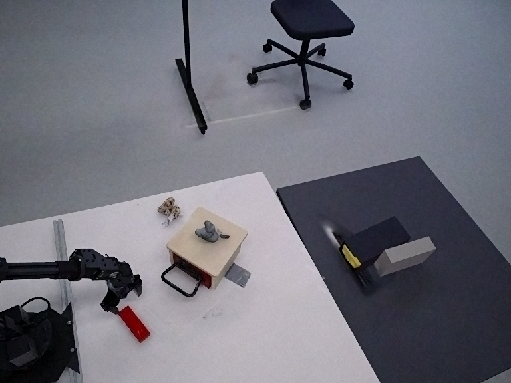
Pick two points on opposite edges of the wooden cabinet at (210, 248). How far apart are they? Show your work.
Real span ≈ 17.2 cm
Edges: (178, 230), (233, 261)
Span in pixels = √((233 - 178)² + (261 - 230)²) = 63 px
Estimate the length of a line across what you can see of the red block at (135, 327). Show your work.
Real span ≈ 9.3 cm
Edges: (122, 309), (145, 339)
Span in pixels = √((145 - 122)² + (339 - 309)²) = 38 px
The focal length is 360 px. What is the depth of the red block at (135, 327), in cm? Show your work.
Depth = focal length · real span / span in pixels = 360 · 9.3 / 38 = 88.1 cm
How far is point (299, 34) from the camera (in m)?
2.280
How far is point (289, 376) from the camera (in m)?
0.834
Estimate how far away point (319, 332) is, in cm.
90.1
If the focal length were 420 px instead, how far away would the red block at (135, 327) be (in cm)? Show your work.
Depth = focal length · real span / span in pixels = 420 · 9.3 / 38 = 102.8 cm
